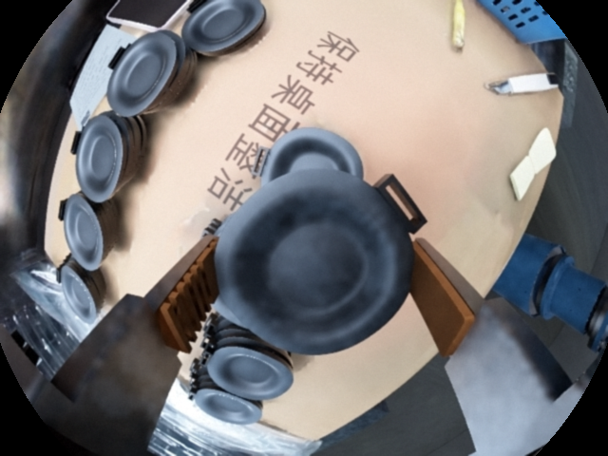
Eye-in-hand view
For a straight-on approach to the cream scraper, what lateral and vertical repositioning does the gripper need first? Give it in millimetres.
=> Right 226 mm, up 55 mm
How far does the arm still need to advance before the fingertips are even with the cream scraper? Give it in millimetres.
=> Around 83 mm
